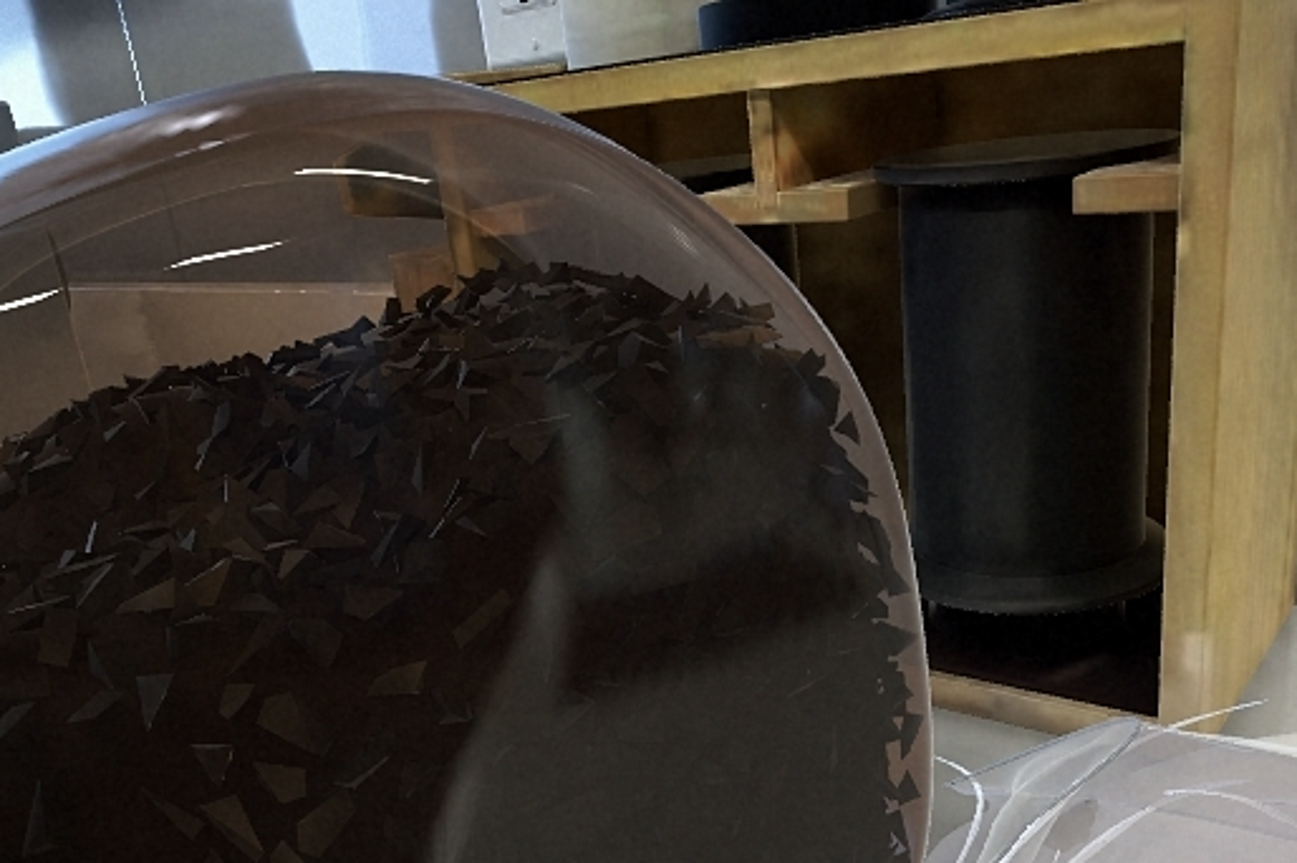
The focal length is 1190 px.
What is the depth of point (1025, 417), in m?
0.334
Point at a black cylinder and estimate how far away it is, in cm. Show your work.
Pixel: (1023, 397)
Endpoints: (1023, 136), (1075, 650)
Span in pixels = sqrt((1075 - 1023)**2 + (650 - 136)**2) = 517 px
Actual span ~ 15.2 cm
Depth = focal length * actual span / span in pixels = 1190 * 15.2 / 517 = 35.0 cm
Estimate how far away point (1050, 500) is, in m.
0.342
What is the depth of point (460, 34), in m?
0.578
